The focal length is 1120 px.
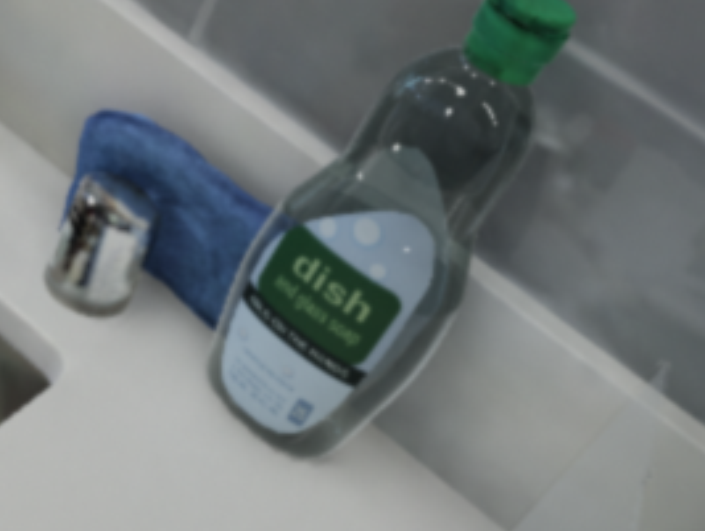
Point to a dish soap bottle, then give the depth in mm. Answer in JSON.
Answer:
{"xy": [397, 231], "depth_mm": 423}

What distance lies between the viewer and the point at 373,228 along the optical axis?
427 mm

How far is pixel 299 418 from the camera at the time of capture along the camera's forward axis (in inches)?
19.03

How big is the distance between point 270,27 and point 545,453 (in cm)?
22.0

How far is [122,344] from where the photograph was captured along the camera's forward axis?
504 mm

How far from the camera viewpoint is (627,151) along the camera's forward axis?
1.448ft

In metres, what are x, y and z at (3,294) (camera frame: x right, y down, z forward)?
(-0.156, 0.013, 0.493)

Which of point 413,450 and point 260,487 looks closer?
point 260,487

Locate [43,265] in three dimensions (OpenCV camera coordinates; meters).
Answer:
(-0.144, 0.000, 0.516)

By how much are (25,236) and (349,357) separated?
176mm

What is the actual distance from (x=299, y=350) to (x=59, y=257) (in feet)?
0.393

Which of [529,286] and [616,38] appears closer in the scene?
[616,38]

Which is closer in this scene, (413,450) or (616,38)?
(616,38)

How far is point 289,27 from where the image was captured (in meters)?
0.484

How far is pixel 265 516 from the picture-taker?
0.475 metres

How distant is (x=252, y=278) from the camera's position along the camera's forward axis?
1.539 ft

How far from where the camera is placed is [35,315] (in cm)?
49.3
